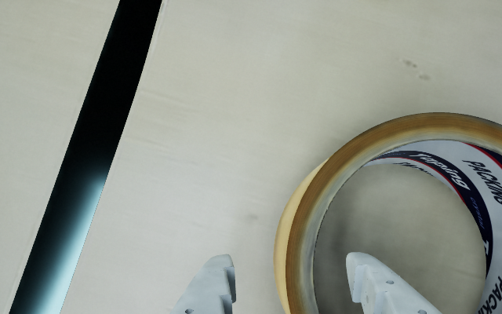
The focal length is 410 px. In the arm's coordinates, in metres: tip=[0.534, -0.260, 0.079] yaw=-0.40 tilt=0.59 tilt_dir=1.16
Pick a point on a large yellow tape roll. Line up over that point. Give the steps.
Large yellow tape roll: at (476, 165)
Spot straight below the gripper: (291, 259)
Error right in the picture ≈ 0.062 m
Error up in the picture ≈ 0.028 m
Picture right, in the arm's axes = (cos(yaw), sin(yaw)) = (cos(-0.40), sin(-0.40)) = (0.921, -0.389)
Picture up, in the arm's axes = (-sin(yaw), cos(yaw)) = (0.389, 0.921)
Move = error right * picture right + error up * picture up = 0.062 * (0.921, -0.389) + 0.028 * (0.389, 0.921) = (0.068, 0.002) m
Goal = tip + move = (0.534, -0.260) + (0.068, 0.002) = (0.602, -0.258) m
Distance to move = sqrt(0.068^2 + 0.002^2) = 0.068 m
Lined up before the move (within 0.02 m)? 0.068 >= 0.02, so no
